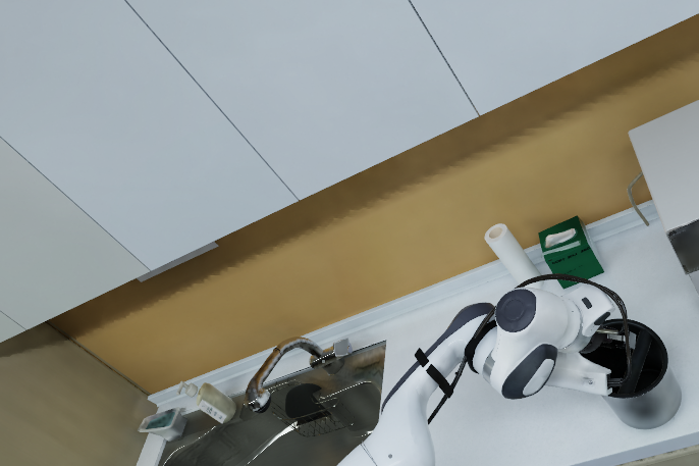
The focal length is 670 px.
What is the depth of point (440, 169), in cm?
168.3
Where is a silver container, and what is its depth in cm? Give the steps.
Location: (653, 410)
Edge pixels: (618, 417), (680, 387)
Apparent span = √((680 - 618)² + (417 - 387)²) = 69 px
Actual span ≈ 13.9 cm
Depth = focal length · actual span / apparent span = 670 · 13.9 / 69 = 135.0 cm
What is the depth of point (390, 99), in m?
1.20
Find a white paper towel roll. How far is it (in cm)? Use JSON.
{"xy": [503, 250], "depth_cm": 167.7}
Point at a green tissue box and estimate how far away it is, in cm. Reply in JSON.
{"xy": [581, 253], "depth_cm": 165.0}
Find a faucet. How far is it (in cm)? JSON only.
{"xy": [258, 407], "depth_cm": 168.9}
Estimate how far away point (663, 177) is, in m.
1.27
